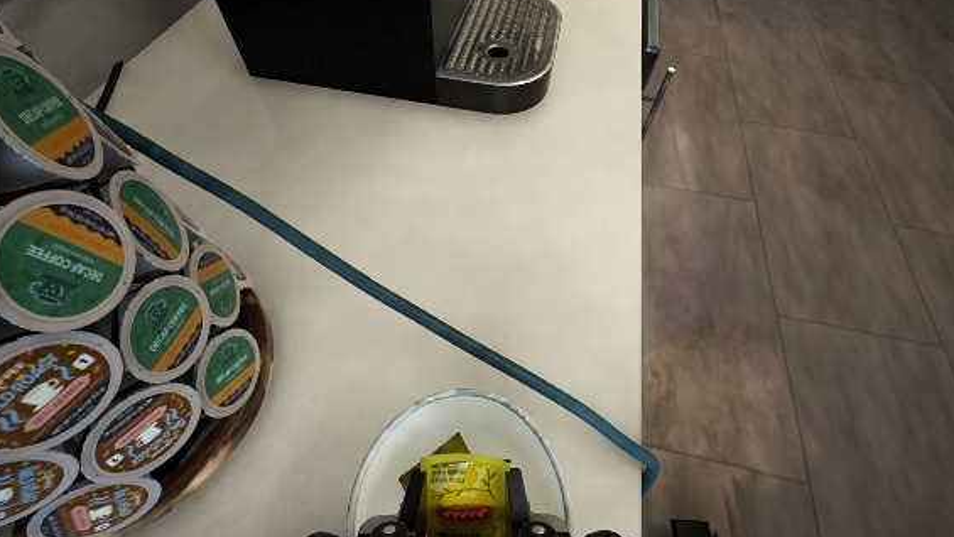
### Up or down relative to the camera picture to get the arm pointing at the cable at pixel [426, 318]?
Up.

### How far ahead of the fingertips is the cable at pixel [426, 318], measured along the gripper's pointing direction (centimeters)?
Approx. 7.2 cm.

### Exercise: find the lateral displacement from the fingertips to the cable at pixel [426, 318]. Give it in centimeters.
2.5 cm to the left.

